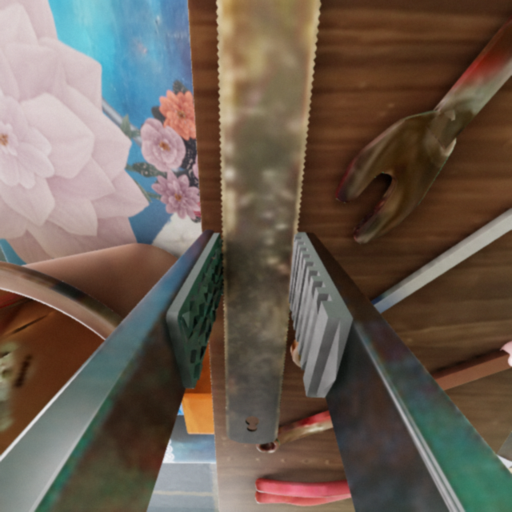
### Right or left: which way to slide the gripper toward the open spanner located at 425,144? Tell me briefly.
Pretty sure it's right.

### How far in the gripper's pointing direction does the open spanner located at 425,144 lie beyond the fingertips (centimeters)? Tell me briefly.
Approximately 2.6 cm.

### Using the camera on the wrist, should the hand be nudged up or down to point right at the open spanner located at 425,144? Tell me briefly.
Go up.

